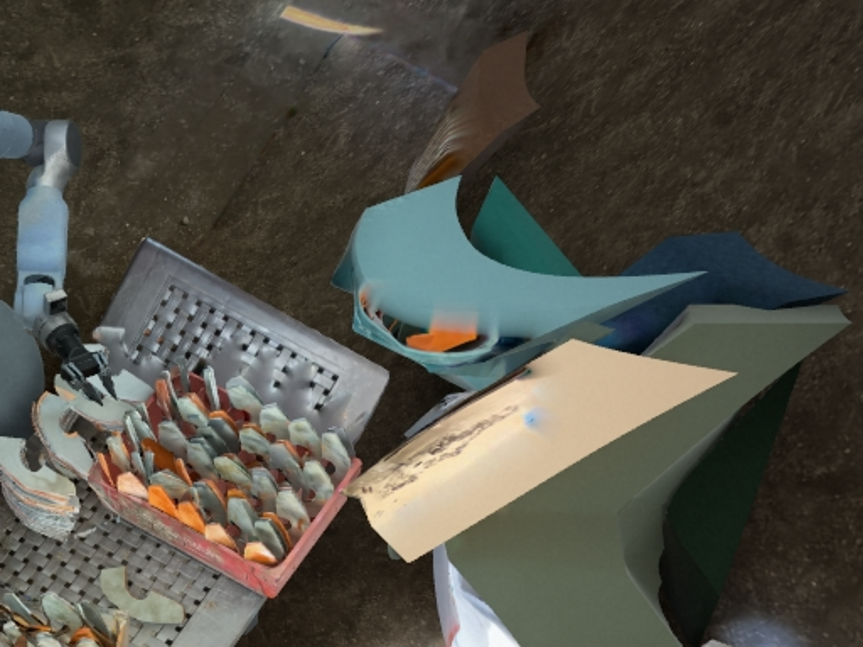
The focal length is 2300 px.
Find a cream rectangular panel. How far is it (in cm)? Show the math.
Position in the image: (489, 443)
Edges: (369, 520), (650, 357)
Span in pixels = sqrt((650 - 369)^2 + (520 - 357)^2) = 325 px
True span: about 65.7 cm
Depth = focal length * true span / span in pixels = 2300 * 65.7 / 325 = 465.0 cm
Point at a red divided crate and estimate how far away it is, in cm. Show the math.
Position in the image: (228, 506)
Edges: (124, 412), (322, 532)
Span in pixels = sqrt((322 - 124)^2 + (532 - 412)^2) = 232 px
True span: about 45.3 cm
Depth = focal length * true span / span in pixels = 2300 * 45.3 / 232 = 449.1 cm
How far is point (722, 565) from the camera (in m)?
4.737
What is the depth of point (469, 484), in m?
4.401
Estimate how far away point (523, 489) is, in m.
4.401
